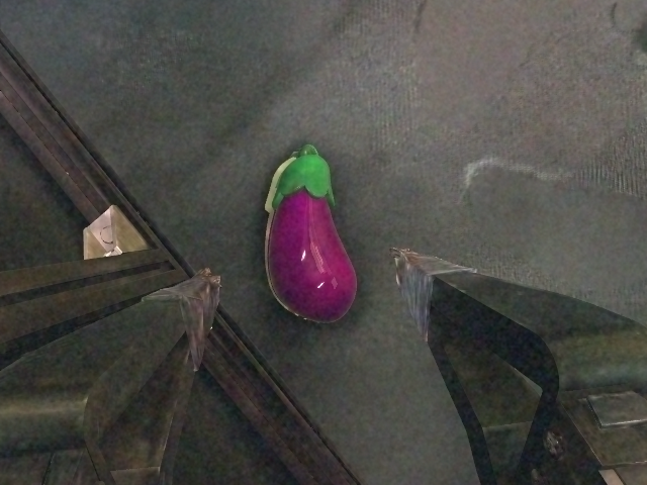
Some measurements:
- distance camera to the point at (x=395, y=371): 22.7 centimetres
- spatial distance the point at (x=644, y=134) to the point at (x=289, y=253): 17.9 centimetres
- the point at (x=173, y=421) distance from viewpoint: 10.9 centimetres
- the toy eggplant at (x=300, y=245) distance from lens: 19.3 centimetres
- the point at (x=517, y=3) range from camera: 21.4 centimetres
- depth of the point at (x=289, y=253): 19.4 centimetres
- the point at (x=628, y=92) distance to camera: 21.3 centimetres
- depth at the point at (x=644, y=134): 21.3 centimetres
